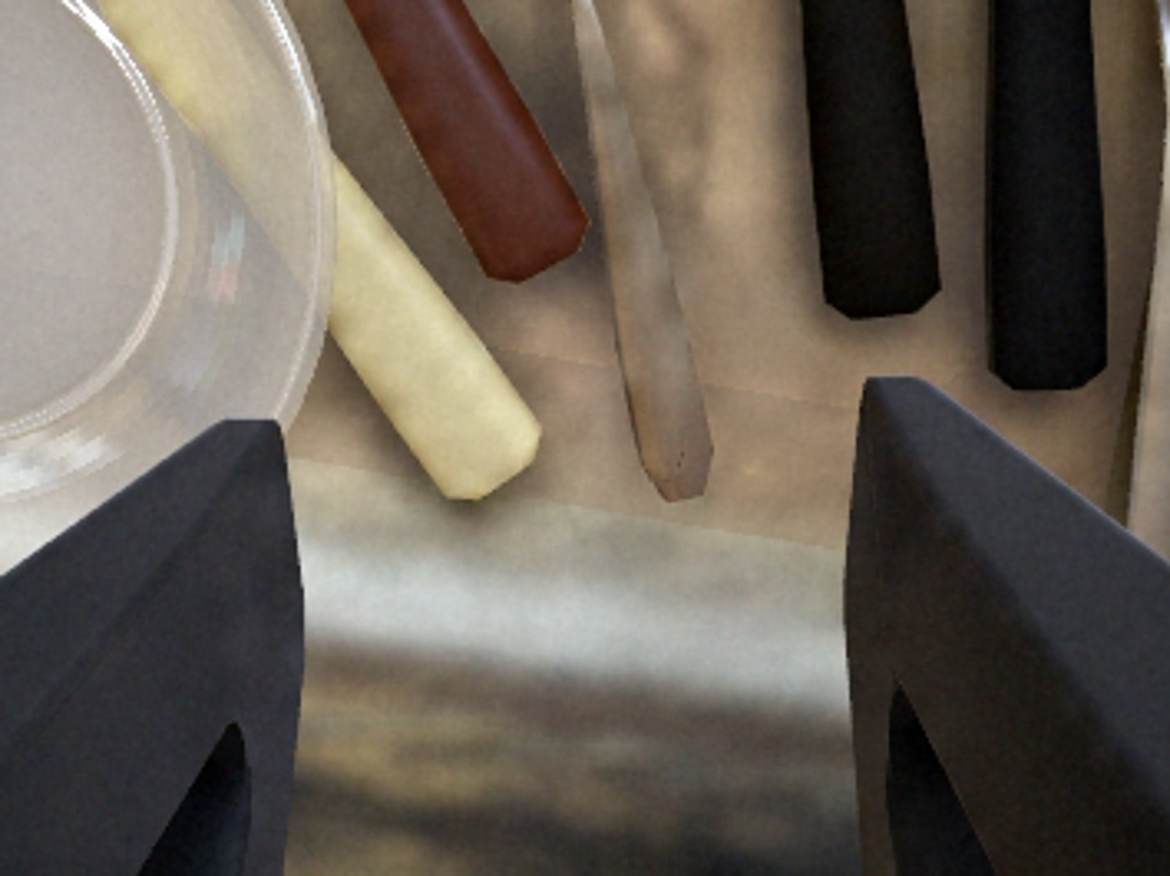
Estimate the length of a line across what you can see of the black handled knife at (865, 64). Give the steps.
Real size ≈ 1.5 cm
Edge pixels: (803, 71), (912, 60)
Size in the image = √((912 − 803)² + (71 − 60)²) = 110 px
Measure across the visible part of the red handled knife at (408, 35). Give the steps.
Real size ≈ 1.5 cm
Edge pixels: (370, 57), (465, 5)
Size in the image = √((465 − 370)² + (57 − 5)²) = 108 px
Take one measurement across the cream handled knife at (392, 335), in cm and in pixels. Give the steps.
Real size ≈ 1.6 cm
Edge pixels: (354, 363), (446, 297)
Size in the image = √((446 − 354)² + (363 − 297)²) = 113 px
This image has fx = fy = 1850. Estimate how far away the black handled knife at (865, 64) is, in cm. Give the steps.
Distance = focal length × real size / size in the image = 1850 × 1.5 / 110 = 25.2 cm
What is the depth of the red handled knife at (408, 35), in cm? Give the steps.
Distance = focal length × real size / size in the image = 1850 × 1.5 / 108 = 25.7 cm
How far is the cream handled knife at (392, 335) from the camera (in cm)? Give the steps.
Distance = focal length × real size / size in the image = 1850 × 1.6 / 113 = 26.2 cm
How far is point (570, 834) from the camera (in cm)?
24.8
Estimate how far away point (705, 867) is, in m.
0.245
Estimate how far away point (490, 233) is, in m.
0.261
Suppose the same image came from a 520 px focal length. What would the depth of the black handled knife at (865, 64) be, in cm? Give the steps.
Distance = focal length × real size / size in the image = 520 × 1.5 / 110 = 7.1 cm
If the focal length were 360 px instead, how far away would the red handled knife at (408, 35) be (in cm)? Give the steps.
Distance = focal length × real size / size in the image = 360 × 1.5 / 108 = 5.0 cm
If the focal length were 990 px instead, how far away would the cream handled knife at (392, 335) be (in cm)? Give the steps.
Distance = focal length × real size / size in the image = 990 × 1.6 / 113 = 14.0 cm
